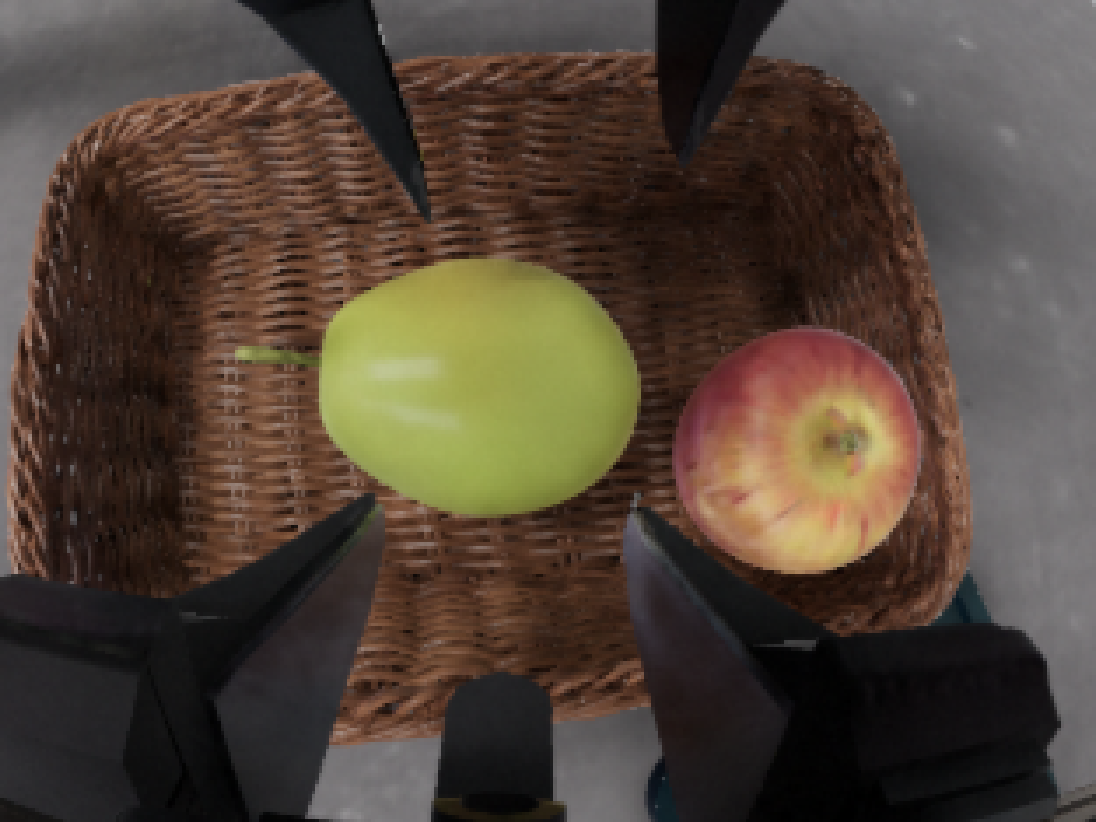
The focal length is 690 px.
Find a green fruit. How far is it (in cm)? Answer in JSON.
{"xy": [411, 411], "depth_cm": 15.6}
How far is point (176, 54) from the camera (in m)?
0.260
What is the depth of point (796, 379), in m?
0.175
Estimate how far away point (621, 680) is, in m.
0.172
